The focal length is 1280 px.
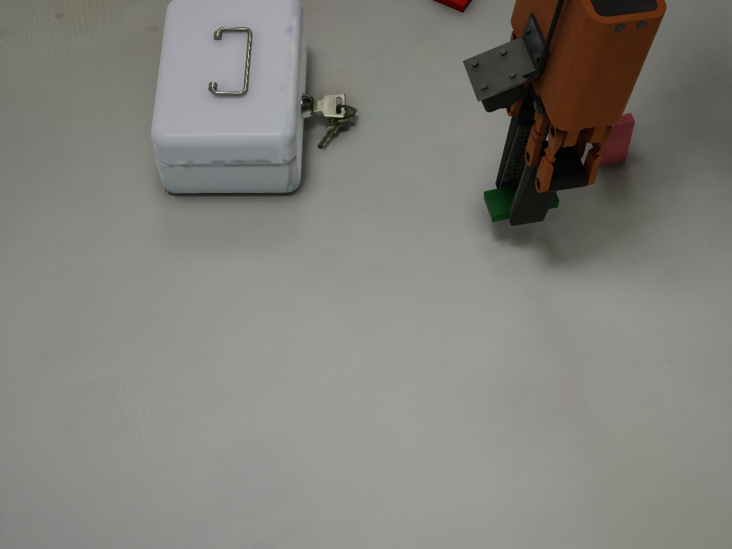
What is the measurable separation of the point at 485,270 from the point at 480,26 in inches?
7.84

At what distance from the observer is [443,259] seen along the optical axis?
80.1 cm

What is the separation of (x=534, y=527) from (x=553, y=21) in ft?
0.91

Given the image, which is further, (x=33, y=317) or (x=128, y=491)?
(x=33, y=317)

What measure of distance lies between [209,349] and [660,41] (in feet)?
1.24

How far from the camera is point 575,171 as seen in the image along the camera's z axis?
70.6 cm

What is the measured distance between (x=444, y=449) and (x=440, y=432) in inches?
0.43

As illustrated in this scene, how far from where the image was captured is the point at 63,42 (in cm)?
90.2

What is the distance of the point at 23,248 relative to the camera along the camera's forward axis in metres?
0.82

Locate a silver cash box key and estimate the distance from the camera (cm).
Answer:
(331, 111), 84.2 cm

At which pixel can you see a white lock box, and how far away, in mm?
(245, 132), 779 mm

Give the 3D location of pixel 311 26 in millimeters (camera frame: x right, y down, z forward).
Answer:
(-39, -174, 901)

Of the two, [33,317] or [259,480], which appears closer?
[259,480]

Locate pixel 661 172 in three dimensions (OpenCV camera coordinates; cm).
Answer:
(19.1, -6.6, 82.8)

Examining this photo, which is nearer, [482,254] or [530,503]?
[530,503]

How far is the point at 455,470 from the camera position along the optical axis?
729 mm

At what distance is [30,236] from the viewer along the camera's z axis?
820mm

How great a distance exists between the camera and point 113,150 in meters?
0.85

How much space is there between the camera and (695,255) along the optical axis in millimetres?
796
